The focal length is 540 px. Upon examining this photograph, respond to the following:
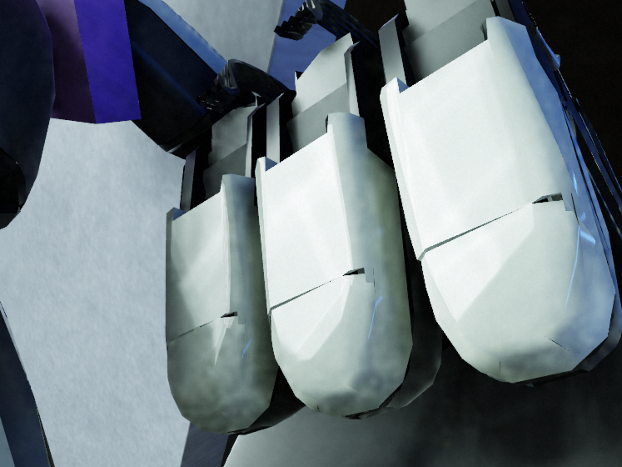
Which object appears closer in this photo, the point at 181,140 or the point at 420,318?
the point at 420,318

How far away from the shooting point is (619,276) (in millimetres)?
74

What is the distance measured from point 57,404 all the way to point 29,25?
0.228 metres

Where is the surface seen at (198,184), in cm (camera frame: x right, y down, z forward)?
(-1.7, -0.7, 8.8)

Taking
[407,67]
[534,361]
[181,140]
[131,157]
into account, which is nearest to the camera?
[534,361]

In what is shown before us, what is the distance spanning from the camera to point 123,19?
3.64 inches

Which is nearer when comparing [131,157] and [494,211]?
[494,211]

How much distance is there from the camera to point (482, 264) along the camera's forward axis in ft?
0.140

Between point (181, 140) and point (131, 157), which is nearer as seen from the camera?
point (181, 140)

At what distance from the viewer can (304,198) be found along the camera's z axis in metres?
0.061

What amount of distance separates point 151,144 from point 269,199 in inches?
5.09

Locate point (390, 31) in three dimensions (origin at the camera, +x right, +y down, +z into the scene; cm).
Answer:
(1.0, -2.4, 6.5)

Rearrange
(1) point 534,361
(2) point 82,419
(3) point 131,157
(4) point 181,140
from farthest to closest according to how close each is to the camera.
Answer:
(2) point 82,419, (3) point 131,157, (4) point 181,140, (1) point 534,361

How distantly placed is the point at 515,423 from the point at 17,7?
0.289 ft

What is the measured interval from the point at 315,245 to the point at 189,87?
0.202 feet

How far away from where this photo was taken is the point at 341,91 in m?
0.073

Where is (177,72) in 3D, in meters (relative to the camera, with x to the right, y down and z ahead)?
(-0.024, -0.030, 0.106)

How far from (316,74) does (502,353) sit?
2.06 inches

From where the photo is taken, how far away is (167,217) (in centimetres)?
8.2

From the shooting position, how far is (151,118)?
10.9 centimetres

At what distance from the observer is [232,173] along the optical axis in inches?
3.37

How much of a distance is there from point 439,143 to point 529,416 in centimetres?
3.9

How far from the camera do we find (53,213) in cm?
23.1
